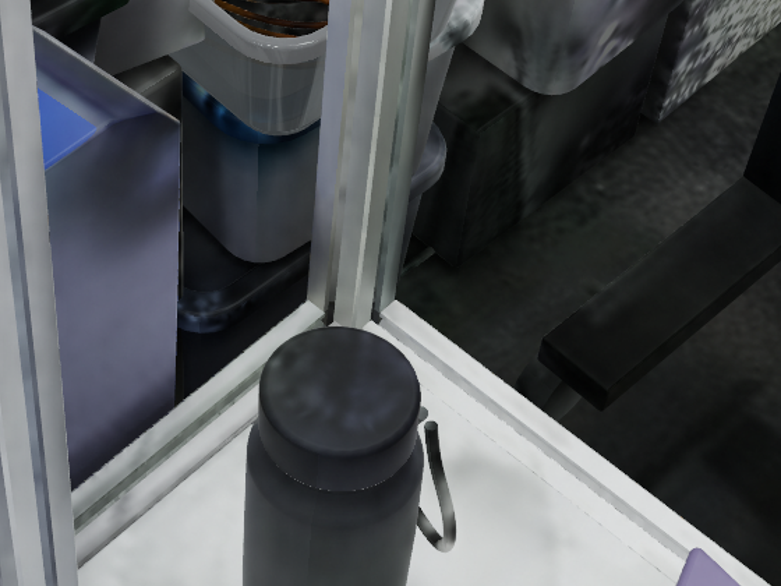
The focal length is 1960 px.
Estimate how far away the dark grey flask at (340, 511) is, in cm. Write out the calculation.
Real size: about 9.7 cm
Opposite edges: (244, 510), (454, 514)
Size in pixels = sqrt((454 - 244)^2 + (514 - 510)^2) = 210 px
Depth = focal length * real size / size in pixels = 1960 * 9.7 / 210 = 90.5 cm
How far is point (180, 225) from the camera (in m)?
1.626
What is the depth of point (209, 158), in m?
1.637
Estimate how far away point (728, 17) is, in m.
2.202
